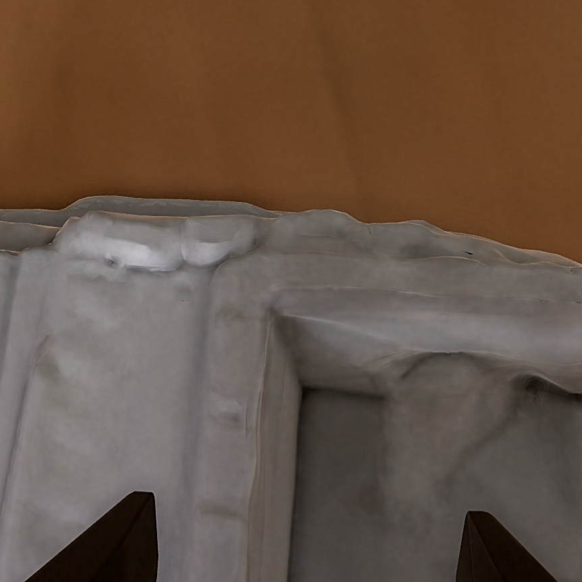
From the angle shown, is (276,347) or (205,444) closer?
(205,444)

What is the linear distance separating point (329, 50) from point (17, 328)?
15.3cm

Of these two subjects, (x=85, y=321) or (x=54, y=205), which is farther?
(x=54, y=205)

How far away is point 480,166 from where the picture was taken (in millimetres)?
242

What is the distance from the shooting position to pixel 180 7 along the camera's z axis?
10.38 inches

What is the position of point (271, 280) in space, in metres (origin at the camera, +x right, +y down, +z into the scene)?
(-0.004, -0.002, 0.145)

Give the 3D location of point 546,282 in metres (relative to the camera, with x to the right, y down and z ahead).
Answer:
(0.047, -0.002, 0.144)

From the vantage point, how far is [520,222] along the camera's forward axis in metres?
0.236

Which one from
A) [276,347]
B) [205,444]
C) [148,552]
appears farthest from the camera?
[276,347]

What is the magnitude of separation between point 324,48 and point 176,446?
161 millimetres

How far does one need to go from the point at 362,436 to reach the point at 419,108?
0.111 m

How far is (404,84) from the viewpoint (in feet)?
0.827

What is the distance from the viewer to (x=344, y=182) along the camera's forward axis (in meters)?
0.241

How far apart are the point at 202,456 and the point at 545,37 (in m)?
0.192

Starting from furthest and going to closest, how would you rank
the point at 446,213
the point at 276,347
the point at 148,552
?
the point at 446,213 → the point at 276,347 → the point at 148,552

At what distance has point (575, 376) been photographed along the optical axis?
0.193 meters

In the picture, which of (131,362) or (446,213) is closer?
(131,362)

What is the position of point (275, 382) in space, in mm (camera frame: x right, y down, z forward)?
(-3, 19, 159)

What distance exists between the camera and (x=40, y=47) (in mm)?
259

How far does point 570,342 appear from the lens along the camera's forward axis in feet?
0.528

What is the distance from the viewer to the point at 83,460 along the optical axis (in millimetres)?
141

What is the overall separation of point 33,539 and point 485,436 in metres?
0.119
